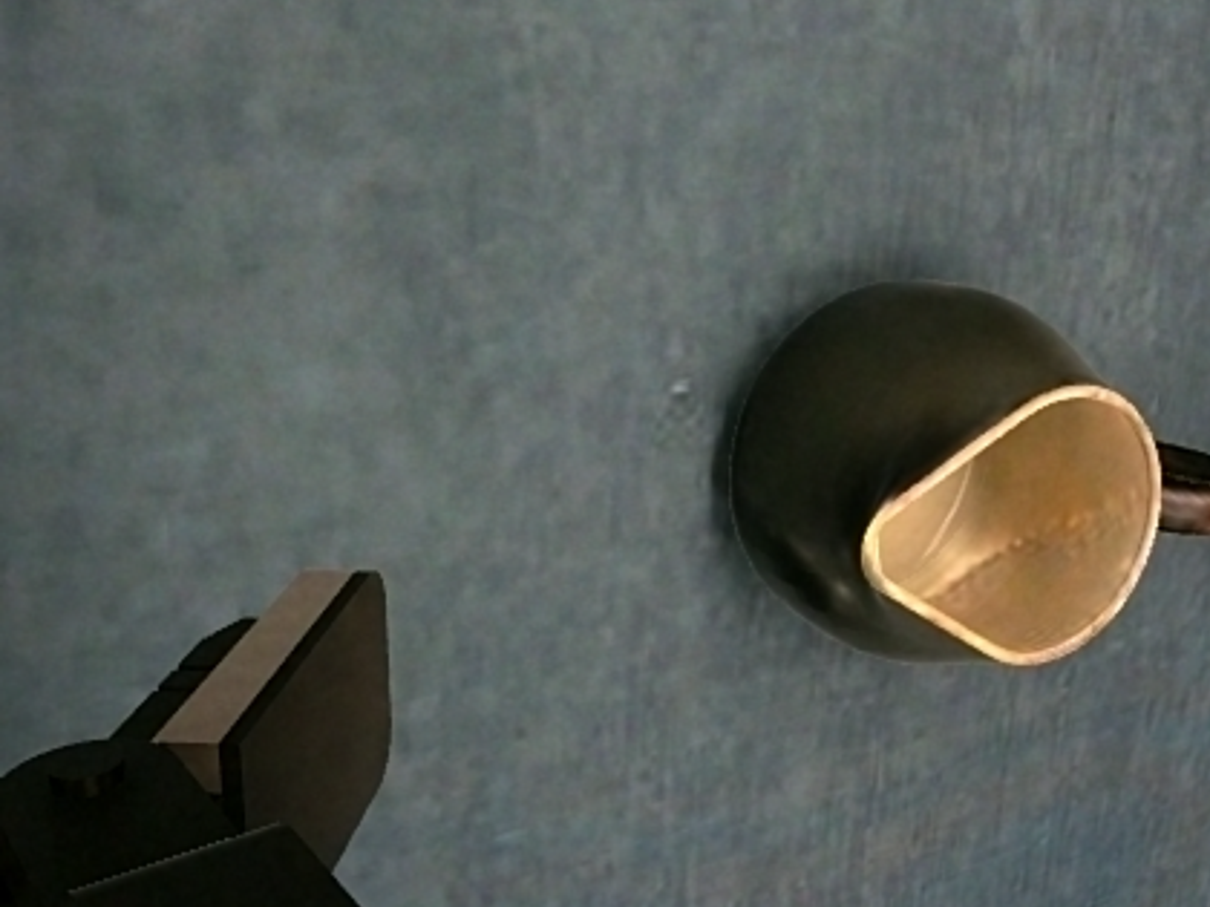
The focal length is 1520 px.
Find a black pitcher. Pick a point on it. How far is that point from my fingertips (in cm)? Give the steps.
Where the fingertips would meet: pixel (822, 650), depth ≈ 15.2 cm
Black pitcher: pixel (1024, 479), depth ≈ 38.5 cm
Forward = object depth - fingertip depth = 38.5 - 15.2 = 23.3 cm
Right of the fingertips ≈ 6.4 cm
Down from the fingertips ≈ 0.5 cm
Total distance = sqrt(forward^2 + right^2 + down^2) = sqrt(23.3^2 + 6.4^2 + 0.5^2) = 24.2 cm
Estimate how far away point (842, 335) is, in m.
0.332
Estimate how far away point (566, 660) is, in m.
0.344
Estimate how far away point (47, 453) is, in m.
0.275
